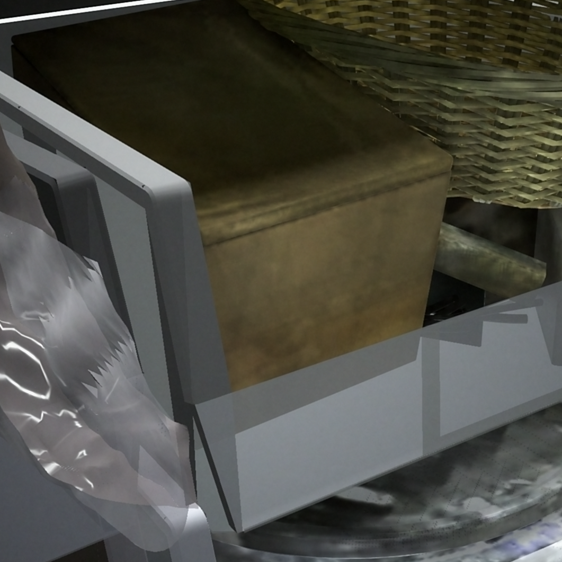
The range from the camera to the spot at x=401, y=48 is 400 mm.
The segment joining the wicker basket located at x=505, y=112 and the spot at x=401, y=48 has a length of 44 mm.
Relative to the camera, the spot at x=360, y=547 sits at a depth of 422 mm.
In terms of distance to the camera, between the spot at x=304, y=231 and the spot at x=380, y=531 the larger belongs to the spot at x=380, y=531.
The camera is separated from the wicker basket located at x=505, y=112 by 397 mm.
